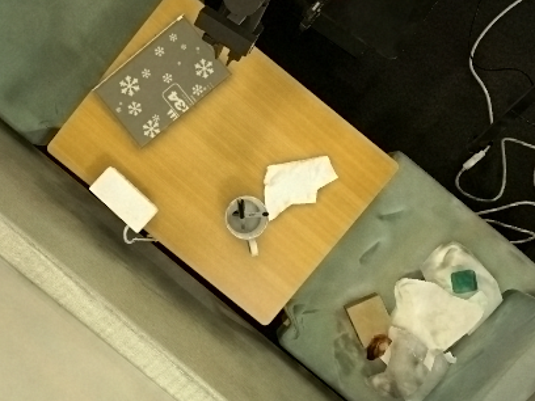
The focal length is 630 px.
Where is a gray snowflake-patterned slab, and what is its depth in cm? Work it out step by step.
Position in the image: (144, 97)
Opposite edges: (137, 52), (186, 111)
Size in pixels = sqrt((186 - 137)^2 + (111 - 52)^2) = 77 px
True size: about 17.2 cm
Depth = focal length * true size / size in pixels = 630 * 17.2 / 77 = 140.7 cm
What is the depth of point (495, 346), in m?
1.54
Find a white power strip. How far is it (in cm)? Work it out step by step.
Position in the image: (106, 186)
Opposite edges: (99, 176), (148, 221)
Size in pixels = sqrt((148 - 99)^2 + (221 - 176)^2) = 67 px
True size: about 14.1 cm
Depth = focal length * true size / size in pixels = 630 * 14.1 / 67 = 132.6 cm
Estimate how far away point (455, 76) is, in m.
2.12
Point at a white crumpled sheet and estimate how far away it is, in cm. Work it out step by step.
Position in the image: (289, 191)
Opposite edges: (264, 195), (332, 167)
Size in pixels = sqrt((332 - 264)^2 + (195 - 167)^2) = 74 px
True size: about 16.6 cm
Depth = focal length * true size / size in pixels = 630 * 16.6 / 74 = 141.3 cm
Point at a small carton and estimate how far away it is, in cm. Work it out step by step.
Position in the image: (369, 315)
Opposite edges: (352, 327), (386, 311)
Size in pixels = sqrt((386 - 352)^2 + (327 - 311)^2) = 38 px
True size: about 9.8 cm
Depth = focal length * true size / size in pixels = 630 * 9.8 / 38 = 162.5 cm
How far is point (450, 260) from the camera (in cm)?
168.5
